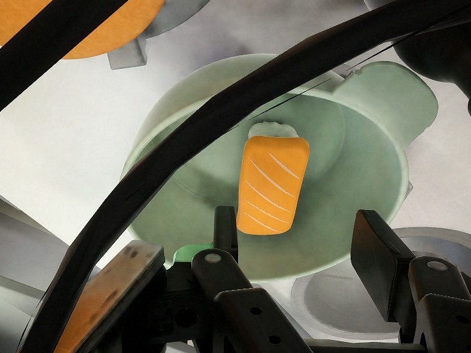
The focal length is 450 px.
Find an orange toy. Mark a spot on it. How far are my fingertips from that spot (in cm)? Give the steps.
Where the fingertips would meet: at (291, 228), depth ≈ 16.8 cm
Orange toy: at (263, 158), depth ≈ 19.1 cm
Forward = object depth − fingertip depth = 19.1 − 16.8 = 2.3 cm
Right of the fingertips ≈ -0.7 cm
Down from the fingertips ≈ -2.6 cm
Total distance = √(forward² + right² + down²) = √(2.3² + (-0.7)² + (-2.6)²) = 3.5 cm
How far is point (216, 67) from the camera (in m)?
0.172
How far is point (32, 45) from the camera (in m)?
0.039
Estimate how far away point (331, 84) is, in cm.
15.8
